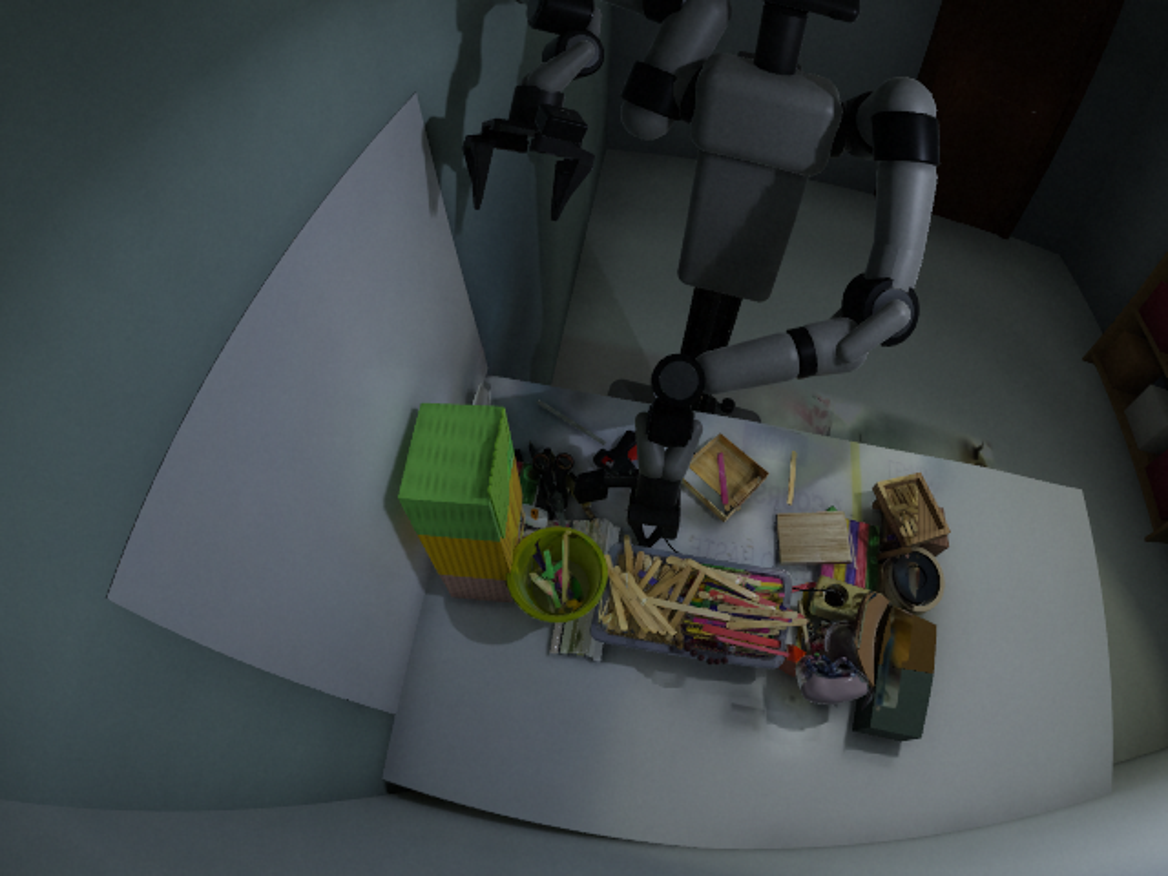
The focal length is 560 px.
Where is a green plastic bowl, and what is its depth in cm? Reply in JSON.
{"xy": [595, 563], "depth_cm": 72.0}
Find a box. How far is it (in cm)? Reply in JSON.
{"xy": [896, 710], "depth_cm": 62.3}
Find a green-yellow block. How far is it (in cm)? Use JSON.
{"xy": [440, 475], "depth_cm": 59.1}
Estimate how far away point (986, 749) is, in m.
0.623
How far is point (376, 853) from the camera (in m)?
0.327
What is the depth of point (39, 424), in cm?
16.4
